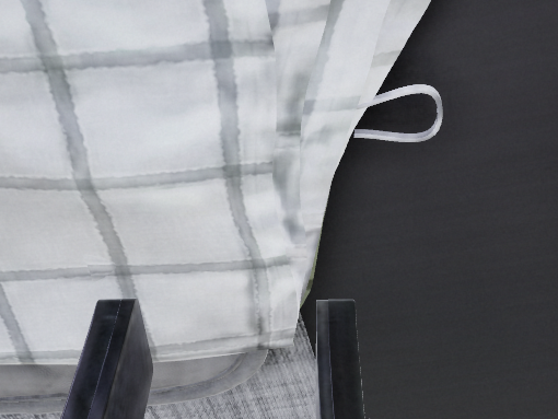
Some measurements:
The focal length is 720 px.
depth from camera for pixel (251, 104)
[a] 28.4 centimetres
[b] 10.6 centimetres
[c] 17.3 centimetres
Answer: [c]
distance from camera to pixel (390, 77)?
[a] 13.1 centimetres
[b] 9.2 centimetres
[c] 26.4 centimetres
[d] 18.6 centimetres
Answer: [d]
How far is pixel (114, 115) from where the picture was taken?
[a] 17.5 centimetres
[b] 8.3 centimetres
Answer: [a]
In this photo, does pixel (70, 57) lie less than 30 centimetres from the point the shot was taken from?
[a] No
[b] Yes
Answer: [b]
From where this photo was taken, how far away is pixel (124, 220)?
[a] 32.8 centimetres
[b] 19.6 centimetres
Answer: [b]
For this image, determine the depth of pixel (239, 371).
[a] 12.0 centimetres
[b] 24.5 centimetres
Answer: [b]
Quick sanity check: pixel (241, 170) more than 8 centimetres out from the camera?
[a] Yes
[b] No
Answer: [a]
